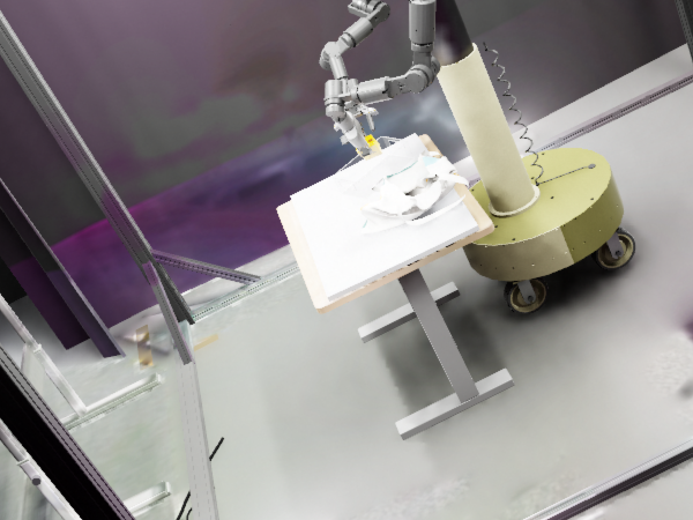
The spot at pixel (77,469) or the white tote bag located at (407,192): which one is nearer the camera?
The spot at pixel (77,469).

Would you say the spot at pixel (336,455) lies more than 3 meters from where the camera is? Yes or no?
Yes.

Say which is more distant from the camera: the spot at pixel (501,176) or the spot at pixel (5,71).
The spot at pixel (5,71).

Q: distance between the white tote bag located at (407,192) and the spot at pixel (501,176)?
Approximately 0.4 meters.

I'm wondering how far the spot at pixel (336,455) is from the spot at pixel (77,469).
Approximately 1.3 meters.

